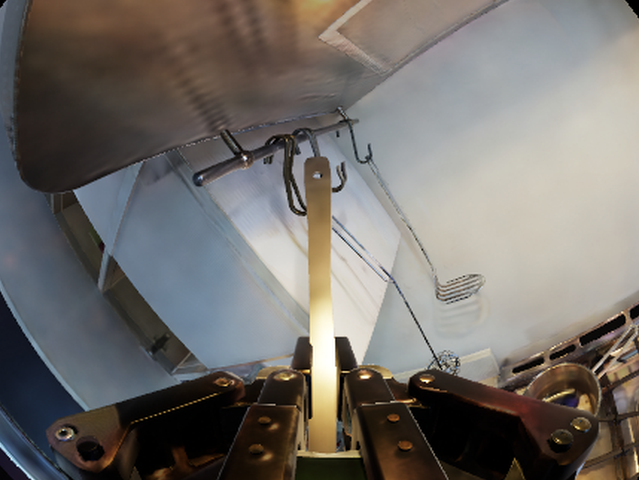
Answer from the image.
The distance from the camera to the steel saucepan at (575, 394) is 32.5 centimeters.
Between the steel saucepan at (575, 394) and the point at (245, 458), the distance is 68.8 centimeters.
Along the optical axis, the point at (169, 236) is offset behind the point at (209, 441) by 22.7 centimeters.
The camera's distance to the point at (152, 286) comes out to 37.5 centimeters.
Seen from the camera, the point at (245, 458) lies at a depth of 3.4 centimeters.
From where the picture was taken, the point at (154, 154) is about 13.2 centimeters away.
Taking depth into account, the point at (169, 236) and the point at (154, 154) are 18.6 centimeters apart.
